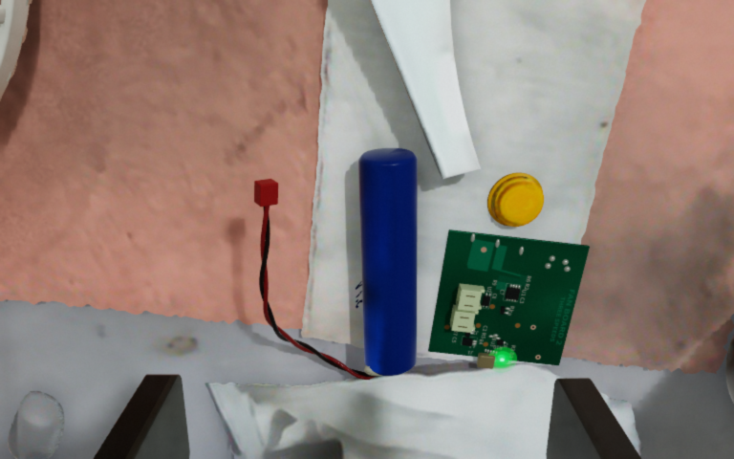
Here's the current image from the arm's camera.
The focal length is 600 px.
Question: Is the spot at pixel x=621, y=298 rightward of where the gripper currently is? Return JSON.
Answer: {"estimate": true}

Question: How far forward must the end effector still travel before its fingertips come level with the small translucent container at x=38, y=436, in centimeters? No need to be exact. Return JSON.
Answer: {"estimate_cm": 8}

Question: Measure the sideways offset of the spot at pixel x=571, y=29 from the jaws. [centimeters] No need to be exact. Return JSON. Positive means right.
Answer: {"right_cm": 6}

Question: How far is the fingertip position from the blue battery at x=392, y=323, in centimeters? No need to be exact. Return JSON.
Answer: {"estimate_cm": 6}

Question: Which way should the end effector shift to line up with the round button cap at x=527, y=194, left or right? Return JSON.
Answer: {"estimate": "right"}

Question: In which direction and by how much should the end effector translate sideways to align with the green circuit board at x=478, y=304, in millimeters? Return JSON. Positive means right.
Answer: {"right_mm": 38}

